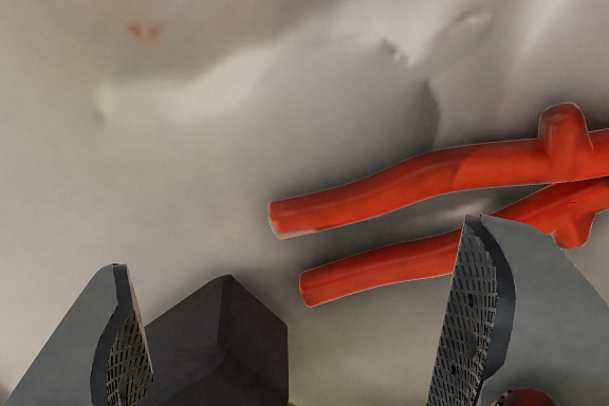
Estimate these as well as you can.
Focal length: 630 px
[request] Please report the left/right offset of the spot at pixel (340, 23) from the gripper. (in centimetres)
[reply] 1.6 cm to the right
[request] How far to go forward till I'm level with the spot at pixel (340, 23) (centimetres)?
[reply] 12.1 cm
